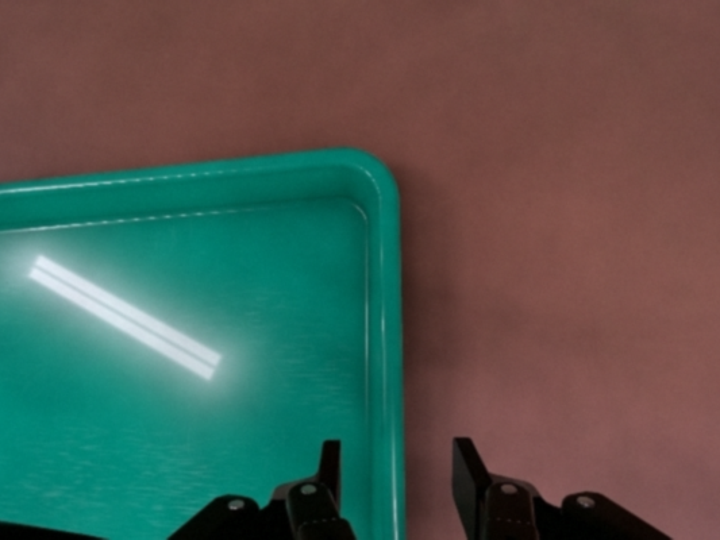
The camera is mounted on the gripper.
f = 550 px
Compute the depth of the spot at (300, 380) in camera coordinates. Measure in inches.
11.8 in
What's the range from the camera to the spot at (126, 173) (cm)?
32.0 cm
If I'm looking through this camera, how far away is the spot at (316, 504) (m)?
0.139 m
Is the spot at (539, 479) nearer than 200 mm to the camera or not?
no
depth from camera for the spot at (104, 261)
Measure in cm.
34.5 cm
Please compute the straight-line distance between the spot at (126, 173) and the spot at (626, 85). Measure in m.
0.281 m
